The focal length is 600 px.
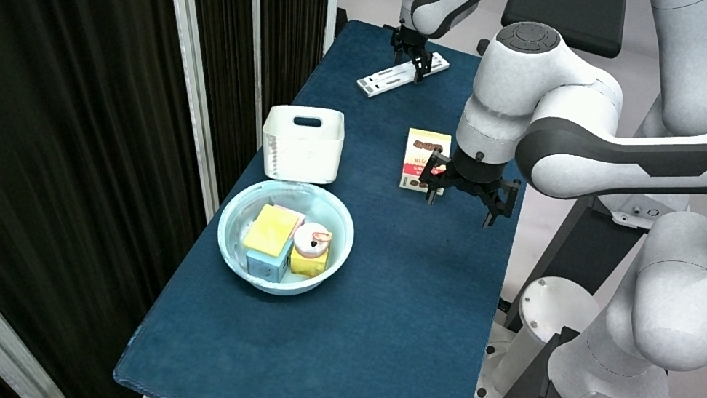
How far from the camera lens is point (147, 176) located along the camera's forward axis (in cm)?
117.3

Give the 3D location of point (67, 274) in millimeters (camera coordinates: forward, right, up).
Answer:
(1062, -509, -134)

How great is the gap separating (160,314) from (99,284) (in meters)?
0.157

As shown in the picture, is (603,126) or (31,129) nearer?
(603,126)

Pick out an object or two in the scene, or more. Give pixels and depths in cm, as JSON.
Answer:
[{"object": "white plastic bin", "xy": [300, 161], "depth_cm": 118.8}, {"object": "toy cake", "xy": [310, 233], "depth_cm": 114.0}, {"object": "long white slab", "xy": [382, 80], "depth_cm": 157.6}, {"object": "yellow block", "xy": [280, 222], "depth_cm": 117.2}]

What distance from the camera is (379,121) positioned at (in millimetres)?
1499

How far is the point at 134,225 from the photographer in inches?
47.41

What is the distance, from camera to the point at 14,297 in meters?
0.957

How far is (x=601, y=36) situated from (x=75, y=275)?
1995 millimetres

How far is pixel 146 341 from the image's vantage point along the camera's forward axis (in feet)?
3.540

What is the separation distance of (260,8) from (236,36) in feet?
0.649

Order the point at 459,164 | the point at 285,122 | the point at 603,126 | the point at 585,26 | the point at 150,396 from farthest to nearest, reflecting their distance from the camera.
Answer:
the point at 585,26, the point at 285,122, the point at 150,396, the point at 459,164, the point at 603,126

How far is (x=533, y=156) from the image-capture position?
65.4 cm

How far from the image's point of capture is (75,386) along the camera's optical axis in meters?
1.249

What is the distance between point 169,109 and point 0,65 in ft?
1.340

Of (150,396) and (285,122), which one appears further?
(285,122)

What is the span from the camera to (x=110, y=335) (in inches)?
51.14

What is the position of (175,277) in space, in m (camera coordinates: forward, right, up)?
(1.166, -0.347, -0.153)
